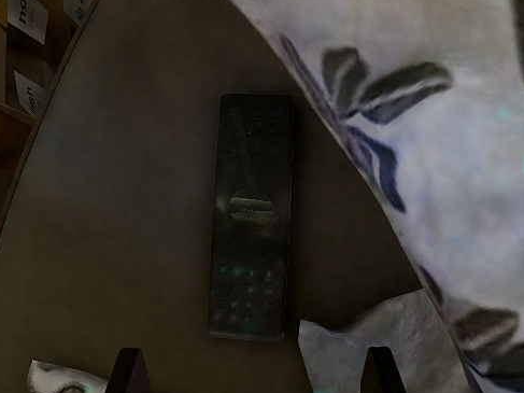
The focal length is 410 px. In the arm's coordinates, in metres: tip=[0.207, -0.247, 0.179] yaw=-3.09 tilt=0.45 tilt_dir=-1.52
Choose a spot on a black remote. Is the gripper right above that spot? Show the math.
Black remote: at (251, 134)
Spot straight below the gripper: (254, 278)
Error right in the image ≈ -0.002 m
Error up in the image ≈ 0.096 m
Image right, in the arm's axes = (cos(yaw), sin(yaw)) = (cos(-3.09), sin(-3.09)) = (-0.999, -0.052)
Image up, in the arm's axes = (-sin(yaw), cos(yaw)) = (0.052, -0.999)
Move = error right · image right + error up · image up = -0.002 · (-0.999, -0.052) + 0.096 · (0.052, -0.999) = (0.007, -0.096) m
Target = tip + move = (0.207, -0.247) + (0.007, -0.096) = (0.214, -0.343) m
Length of the move = √(0.007² + (-0.096)²) = 0.096 m
Lined up (within 0.02 m)? 0.096 ≥ 0.02, so no
